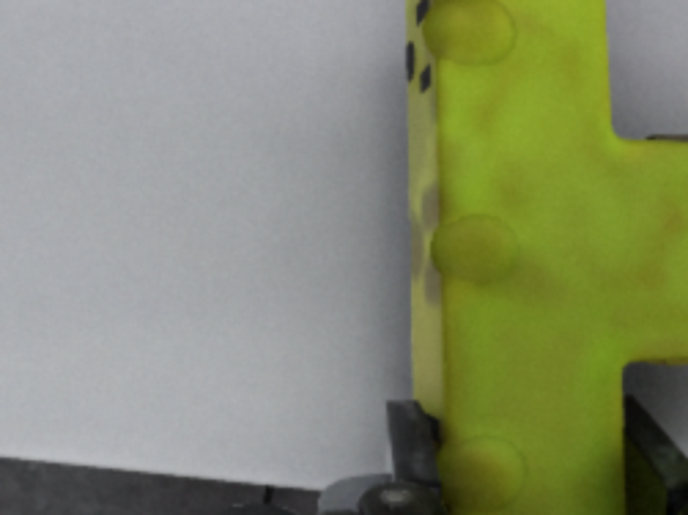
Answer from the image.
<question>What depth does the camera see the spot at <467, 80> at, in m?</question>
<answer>0.148m</answer>
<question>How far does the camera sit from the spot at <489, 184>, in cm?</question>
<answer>14.7cm</answer>
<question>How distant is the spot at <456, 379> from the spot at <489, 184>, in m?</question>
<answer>0.033m</answer>
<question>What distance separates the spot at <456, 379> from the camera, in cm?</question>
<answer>14.5cm</answer>
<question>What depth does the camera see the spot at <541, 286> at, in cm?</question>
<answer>14.8cm</answer>
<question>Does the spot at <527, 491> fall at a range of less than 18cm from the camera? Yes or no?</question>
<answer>yes</answer>
